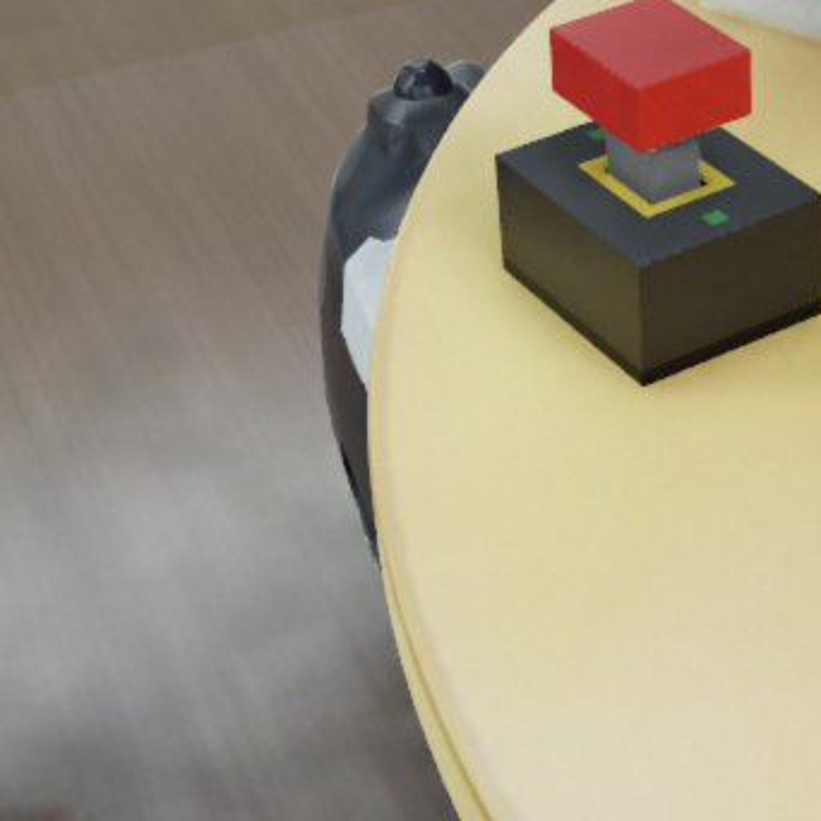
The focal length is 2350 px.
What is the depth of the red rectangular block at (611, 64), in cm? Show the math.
Actual size ≈ 5.5 cm
Endpoints: (556, 26), (705, 130)
Size in the image = √((705 − 556)² + (130 − 26)²) = 182 px
Distance = focal length × actual size ÷ size in the image = 2350 × 5.5 ÷ 182 = 71.0 cm
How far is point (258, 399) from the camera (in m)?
1.981
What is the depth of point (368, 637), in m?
1.719
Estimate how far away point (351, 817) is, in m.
1.568
